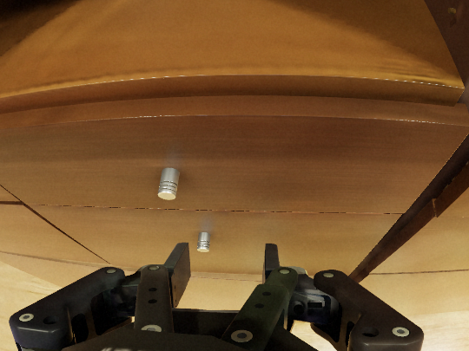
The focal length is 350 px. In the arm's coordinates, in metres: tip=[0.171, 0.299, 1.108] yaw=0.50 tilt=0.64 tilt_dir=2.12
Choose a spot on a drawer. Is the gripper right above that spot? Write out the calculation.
Drawer: pixel (294, 158)
Where the gripper would land: (265, 334)
Gap right in the image ~ 0.038 m
Gap up in the image ~ 0.055 m
Image right, in the arm's axes = (cos(yaw), sin(yaw)) = (cos(0.50), sin(0.50)) = (0.878, 0.479)
Image up, in the arm's axes = (-sin(yaw), cos(yaw)) = (-0.479, 0.878)
Move = gap right * image right + gap up * image up = 0.038 * (0.878, 0.479) + 0.055 * (-0.479, 0.878) = (0.007, 0.066) m
Goal = tip + move = (0.171, 0.299) + (0.007, 0.066) = (0.178, 0.365) m
Length of the move = sqrt(0.007**2 + 0.066**2) = 0.066 m
Lined up (within 0.02 m)? 0.066 >= 0.02, so no
